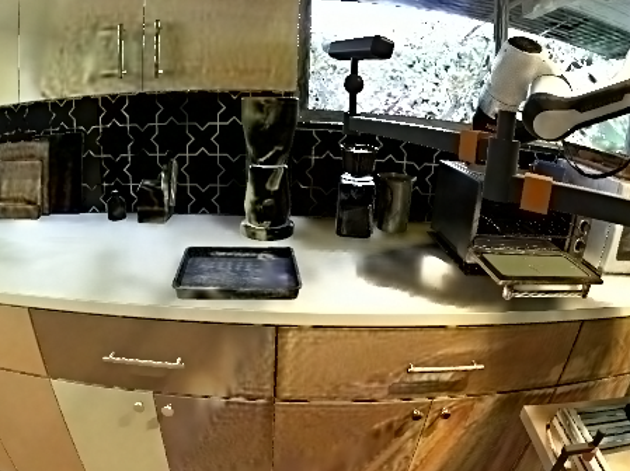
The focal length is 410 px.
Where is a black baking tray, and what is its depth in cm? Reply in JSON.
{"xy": [191, 283], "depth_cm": 93.7}
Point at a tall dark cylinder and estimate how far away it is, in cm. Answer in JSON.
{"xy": [261, 168], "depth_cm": 115.7}
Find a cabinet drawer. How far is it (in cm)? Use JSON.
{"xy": [378, 366], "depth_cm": 89.5}
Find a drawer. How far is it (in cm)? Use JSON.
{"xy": [612, 348], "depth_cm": 89.1}
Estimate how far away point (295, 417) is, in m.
0.955
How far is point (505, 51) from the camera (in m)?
0.638
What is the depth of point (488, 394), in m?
0.938
